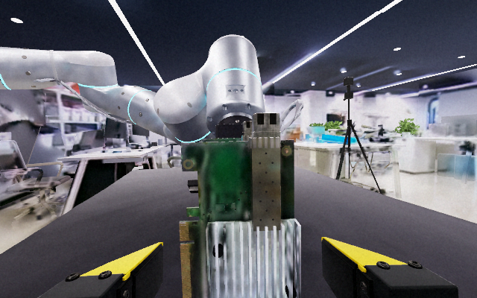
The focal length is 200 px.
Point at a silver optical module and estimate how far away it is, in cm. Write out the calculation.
Position in the image: (263, 127)
Endpoints: (251, 127), (280, 127)
Apparent size = 280 - 251 = 29 px
True size ~ 1.4 cm
Distance = focal length * true size / apparent size = 200 * 1.4 / 29 = 9.7 cm
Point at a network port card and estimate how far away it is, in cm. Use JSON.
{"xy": [246, 264], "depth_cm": 11.5}
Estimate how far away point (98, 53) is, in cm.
57.0
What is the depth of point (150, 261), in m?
0.087
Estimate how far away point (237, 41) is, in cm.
37.4
